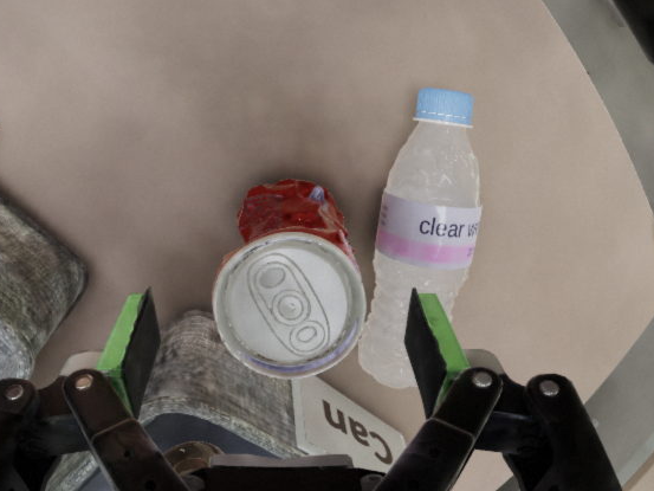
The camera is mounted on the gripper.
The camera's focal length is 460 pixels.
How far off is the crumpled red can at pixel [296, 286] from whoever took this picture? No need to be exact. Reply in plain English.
It's 0.14m away.

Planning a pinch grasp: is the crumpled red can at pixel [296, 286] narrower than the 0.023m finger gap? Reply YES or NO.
NO

